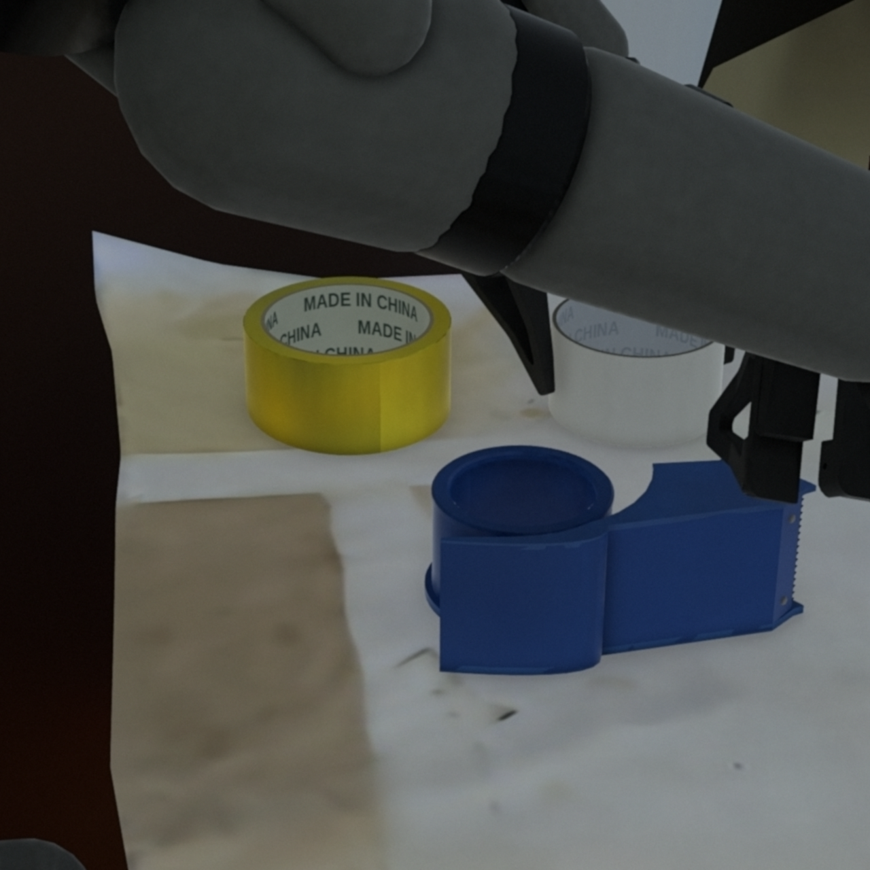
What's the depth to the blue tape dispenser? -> about 79.1 cm
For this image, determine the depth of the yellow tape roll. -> about 92.4 cm
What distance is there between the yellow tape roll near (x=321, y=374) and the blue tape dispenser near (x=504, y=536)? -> about 16.7 cm
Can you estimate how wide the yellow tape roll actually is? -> about 9.4 cm
